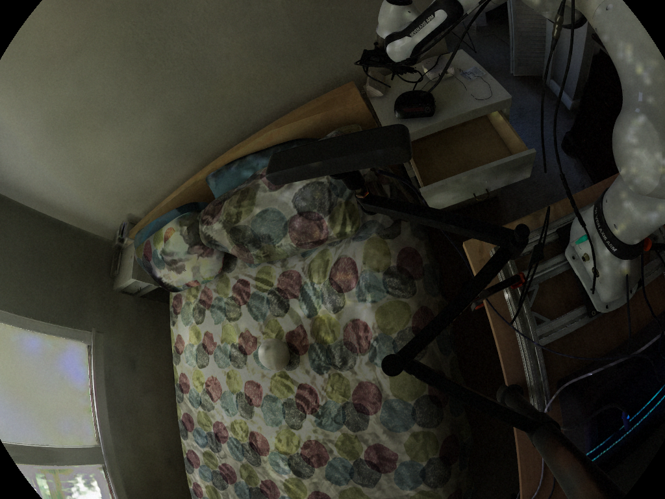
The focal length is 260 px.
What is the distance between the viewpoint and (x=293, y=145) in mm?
1017

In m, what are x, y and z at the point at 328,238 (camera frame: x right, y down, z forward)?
(-0.013, -0.039, 0.949)

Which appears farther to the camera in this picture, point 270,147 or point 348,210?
point 270,147

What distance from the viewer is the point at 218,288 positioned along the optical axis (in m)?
1.24

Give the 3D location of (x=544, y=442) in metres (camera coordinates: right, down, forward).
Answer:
(0.231, 0.211, 0.164)

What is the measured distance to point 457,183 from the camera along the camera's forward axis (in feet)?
2.30

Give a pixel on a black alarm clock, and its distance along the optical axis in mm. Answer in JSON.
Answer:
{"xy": [408, 109], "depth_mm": 734}

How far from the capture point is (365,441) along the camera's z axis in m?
0.73

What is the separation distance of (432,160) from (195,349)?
1436mm

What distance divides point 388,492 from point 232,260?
1.22 m

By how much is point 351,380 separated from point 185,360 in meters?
1.00

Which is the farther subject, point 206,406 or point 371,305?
point 206,406

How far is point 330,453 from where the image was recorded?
76.0cm

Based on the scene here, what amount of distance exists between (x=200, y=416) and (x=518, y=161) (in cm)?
174.9

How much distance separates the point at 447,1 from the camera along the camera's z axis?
0.32 m

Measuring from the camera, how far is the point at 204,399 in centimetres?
109.4

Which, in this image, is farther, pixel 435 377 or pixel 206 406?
pixel 206 406

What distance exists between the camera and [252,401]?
95.3cm
